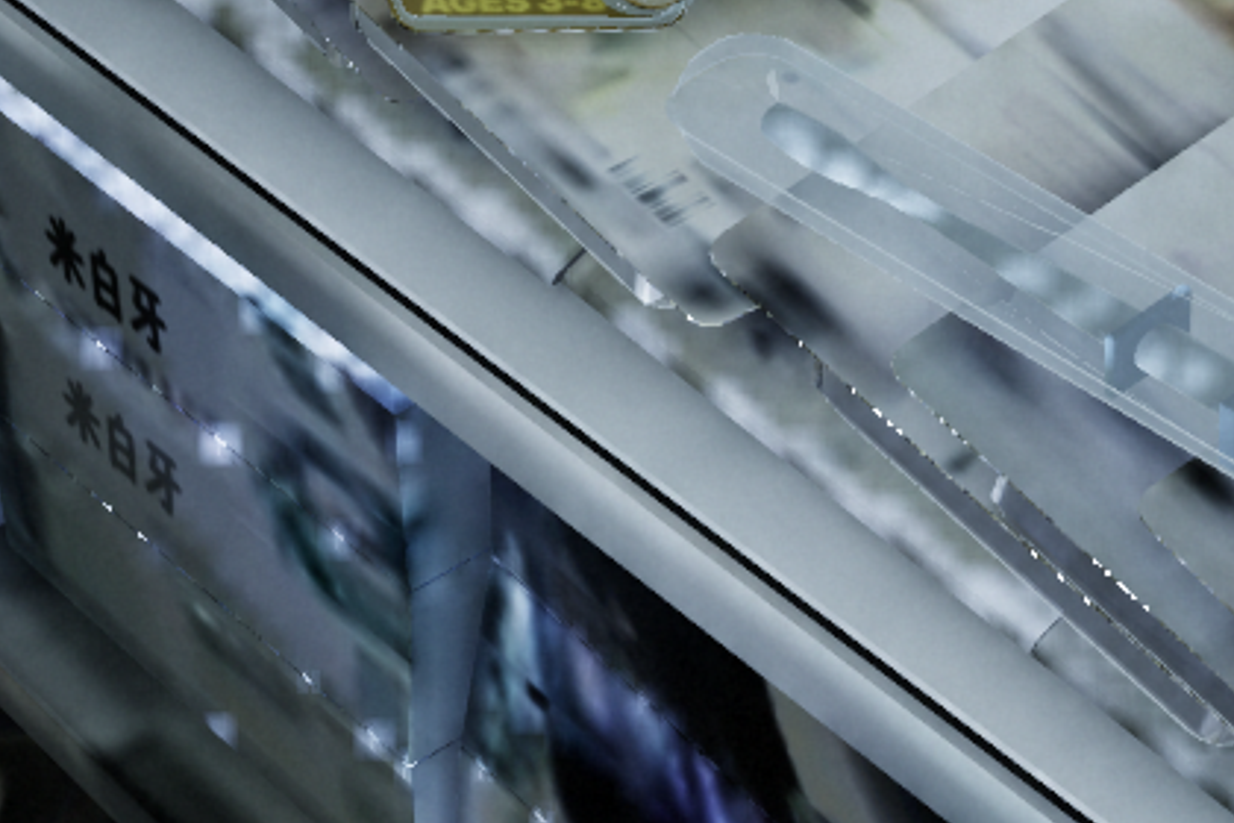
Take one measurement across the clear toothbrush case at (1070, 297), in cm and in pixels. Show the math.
True span ≈ 3.2 cm
Edge pixels: (1034, 359), (1111, 229)
Span in the image = √((1111 − 1034)² + (359 − 229)²) = 151 px
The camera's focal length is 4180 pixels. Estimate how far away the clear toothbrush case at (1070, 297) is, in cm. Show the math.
Distance from the camera = focal length × true span / span in the image = 4180 × 3.2 / 151 = 88.6 cm
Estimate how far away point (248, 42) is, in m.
1.09
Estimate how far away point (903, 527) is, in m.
0.95
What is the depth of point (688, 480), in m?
0.97
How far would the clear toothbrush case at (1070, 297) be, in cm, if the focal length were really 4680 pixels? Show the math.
Distance from the camera = focal length × true span / span in the image = 4680 × 3.2 / 151 = 99.2 cm
